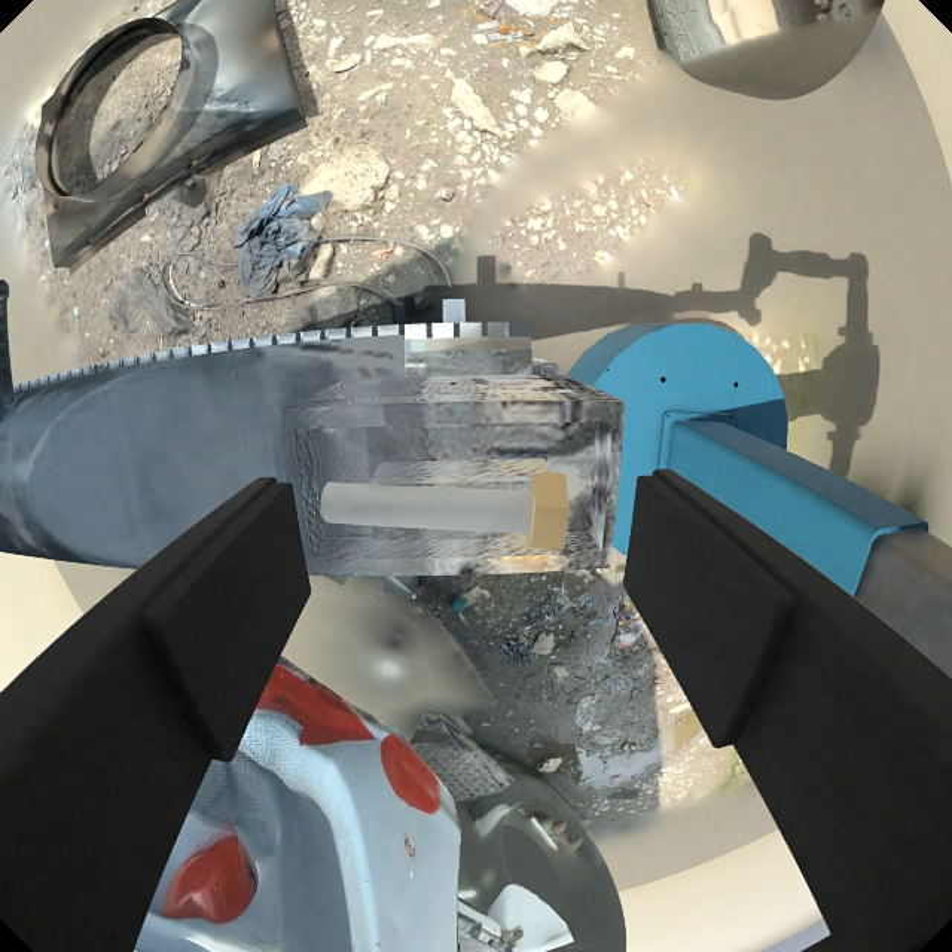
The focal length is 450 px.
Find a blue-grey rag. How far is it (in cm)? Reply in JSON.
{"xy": [261, 247], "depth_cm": 94.6}
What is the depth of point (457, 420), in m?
0.09
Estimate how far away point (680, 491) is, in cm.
6.4
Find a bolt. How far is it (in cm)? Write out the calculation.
Position in the image: (478, 515)
Edge pixels: (321, 511), (567, 511)
Size in pixels = 567 - 321 = 246 px
True size ≈ 4.6 cm
Depth = focal length · true size / size in pixels = 450 · 4.6 / 246 = 8.4 cm
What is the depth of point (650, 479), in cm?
7.1
